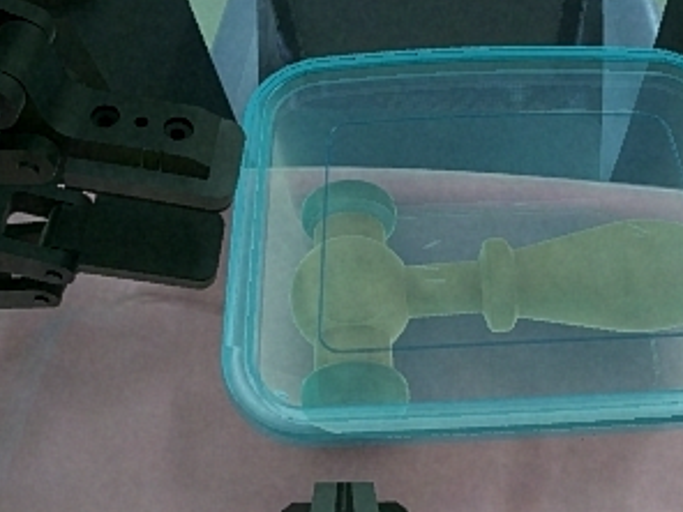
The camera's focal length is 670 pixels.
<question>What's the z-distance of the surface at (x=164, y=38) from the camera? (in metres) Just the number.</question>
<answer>0.46</answer>
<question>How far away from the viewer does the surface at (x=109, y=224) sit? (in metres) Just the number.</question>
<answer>0.17</answer>
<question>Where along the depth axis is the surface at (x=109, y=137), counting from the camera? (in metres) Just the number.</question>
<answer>0.13</answer>
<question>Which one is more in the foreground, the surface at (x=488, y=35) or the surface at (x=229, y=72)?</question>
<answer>surface at (x=488, y=35)</answer>
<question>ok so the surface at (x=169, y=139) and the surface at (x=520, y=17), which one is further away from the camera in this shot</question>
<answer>surface at (x=520, y=17)</answer>
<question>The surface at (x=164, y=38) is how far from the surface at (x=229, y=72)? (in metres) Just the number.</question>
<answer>0.31</answer>
